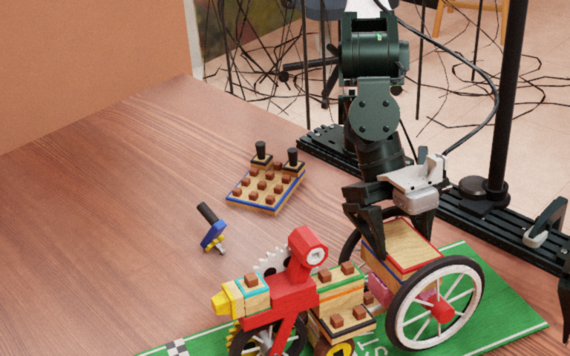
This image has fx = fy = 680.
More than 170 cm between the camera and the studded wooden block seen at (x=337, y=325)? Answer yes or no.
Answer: No.
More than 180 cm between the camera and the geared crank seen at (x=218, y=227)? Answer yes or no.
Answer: No.
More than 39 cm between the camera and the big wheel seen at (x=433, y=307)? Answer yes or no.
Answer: Yes.
